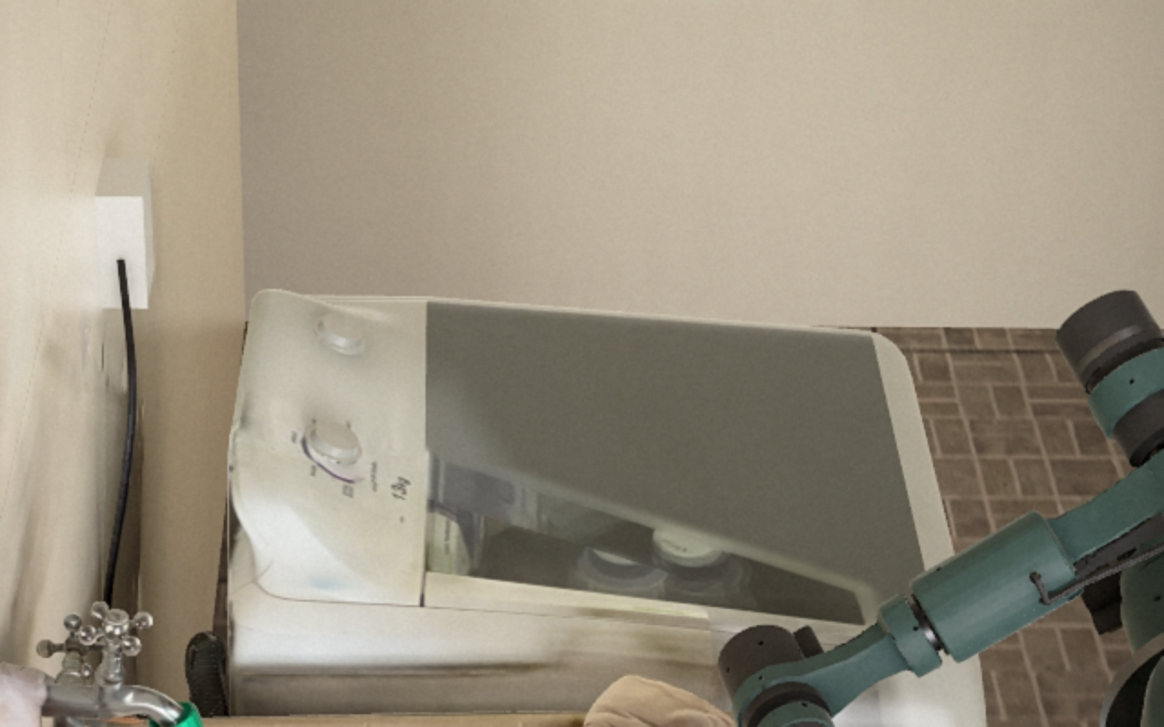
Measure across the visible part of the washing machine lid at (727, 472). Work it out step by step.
Physical size ≈ 42.7 cm
Endpoints: (425, 452), (905, 485)
Size in pixels = √((905 − 425)² + (485 − 452)²) = 481 px
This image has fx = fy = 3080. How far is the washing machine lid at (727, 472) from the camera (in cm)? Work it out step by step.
Depth = focal length × physical size / size in pixels = 3080 × 42.7 / 481 = 273.4 cm
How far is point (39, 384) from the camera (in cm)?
225.1
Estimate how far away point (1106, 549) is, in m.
1.855
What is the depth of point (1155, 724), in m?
1.877
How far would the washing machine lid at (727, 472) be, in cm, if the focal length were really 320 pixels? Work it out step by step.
Depth = focal length × physical size / size in pixels = 320 × 42.7 / 481 = 28.4 cm
